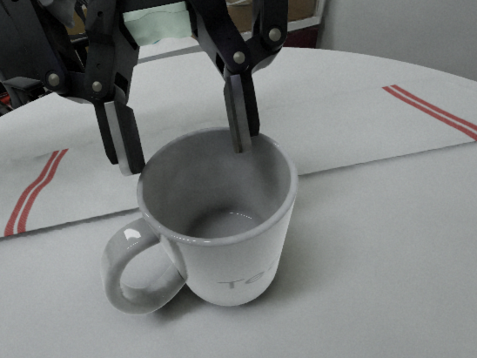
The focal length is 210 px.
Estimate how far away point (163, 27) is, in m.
0.106
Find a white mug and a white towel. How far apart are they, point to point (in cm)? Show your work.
White mug: pixel (199, 226), depth ≈ 18.7 cm
White towel: pixel (442, 108), depth ≈ 27.0 cm
Difference in the image plane ≈ 34.0 cm
Depth difference = 27.0 − 18.7 = 8.3 cm
Total distance = √(difference in the image plane² + depth difference²) = √(34.0² + 8.3²) = 35.0 cm
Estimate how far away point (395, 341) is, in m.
0.124
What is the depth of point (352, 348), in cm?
12.4
